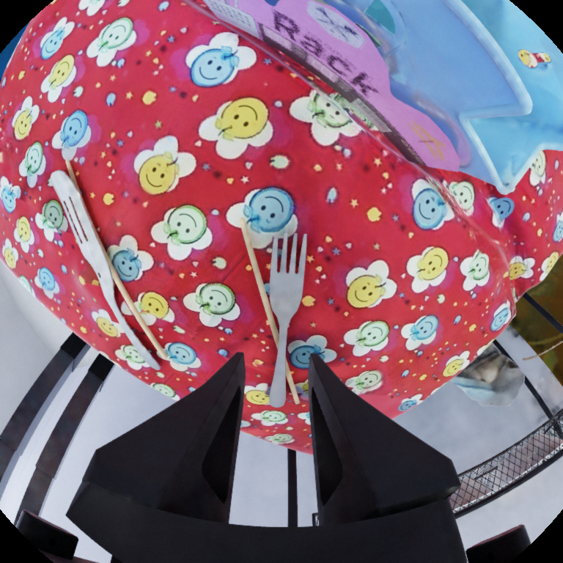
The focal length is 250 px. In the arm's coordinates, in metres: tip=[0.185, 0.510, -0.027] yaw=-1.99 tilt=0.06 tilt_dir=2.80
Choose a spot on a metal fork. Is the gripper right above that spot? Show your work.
Metal fork: pixel (282, 303)
Spot straight below the gripper: (278, 284)
Gap right in the picture ≈ 0.003 m
Gap up in the picture ≈ -0.014 m
Picture right, in the arm's axes = (cos(yaw), sin(yaw)) = (cos(-1.99), sin(-1.99)) = (-0.407, -0.913)
Picture up, in the arm's axes = (-sin(yaw), cos(yaw)) = (0.913, -0.407)
Move = gap right × picture right + gap up × picture up = 0.003 × (-0.407, -0.913) + (-0.014) × (0.913, -0.407) = (-0.014, 0.003) m
Target = tip + move = (0.185, 0.510) + (-0.014, 0.003) = (0.171, 0.513) m
Length of the move = √((-0.014)² + 0.003²) = 0.014 m
Lined up (within 0.02 m)? 0.014 < 0.02, so yes
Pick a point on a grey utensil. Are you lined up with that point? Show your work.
Grey utensil: pixel (94, 256)
Spot straight below the gripper: (278, 284)
Gap right in the picture ≈ -0.141 m
Gap up in the picture ≈ 0.025 m
Picture right, in the arm's axes = (cos(yaw), sin(yaw)) = (cos(-1.99), sin(-1.99)) = (-0.407, -0.913)
Picture up, in the arm's axes = (-sin(yaw), cos(yaw)) = (0.913, -0.407)
Move = gap right × picture right + gap up × picture up = -0.141 × (-0.407, -0.913) + 0.025 × (0.913, -0.407) = (0.080, 0.119) m
Target = tip + move = (0.185, 0.510) + (0.080, 0.119) = (0.265, 0.629) m
Length of the move = √(0.080² + 0.119²) = 0.143 m
Lined up (within 0.02 m)? 0.143 ≥ 0.02, so no
